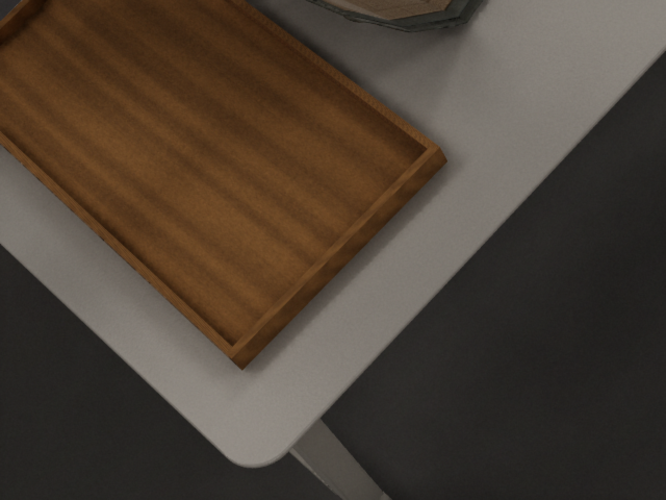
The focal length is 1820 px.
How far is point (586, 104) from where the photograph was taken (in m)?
1.599

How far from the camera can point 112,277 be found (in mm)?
1681

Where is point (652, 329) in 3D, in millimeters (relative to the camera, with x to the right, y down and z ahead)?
(413, 103, 2352)

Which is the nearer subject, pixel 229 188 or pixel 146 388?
pixel 229 188

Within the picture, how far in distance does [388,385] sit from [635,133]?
48.5 centimetres

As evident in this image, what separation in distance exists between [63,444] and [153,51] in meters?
0.923

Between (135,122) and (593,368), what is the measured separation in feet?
2.777

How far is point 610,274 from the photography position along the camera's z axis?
94.82 inches

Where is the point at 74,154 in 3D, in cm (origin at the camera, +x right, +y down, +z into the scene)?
(-24.9, -9.2, 175.6)

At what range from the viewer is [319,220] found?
1625 mm

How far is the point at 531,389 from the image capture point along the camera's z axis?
2367mm

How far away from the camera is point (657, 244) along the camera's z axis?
7.898 ft

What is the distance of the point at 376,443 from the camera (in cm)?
240.1

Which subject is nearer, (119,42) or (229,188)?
(229,188)

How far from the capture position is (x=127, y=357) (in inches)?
64.32

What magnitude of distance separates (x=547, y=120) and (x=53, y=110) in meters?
0.501

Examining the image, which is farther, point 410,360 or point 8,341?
point 8,341
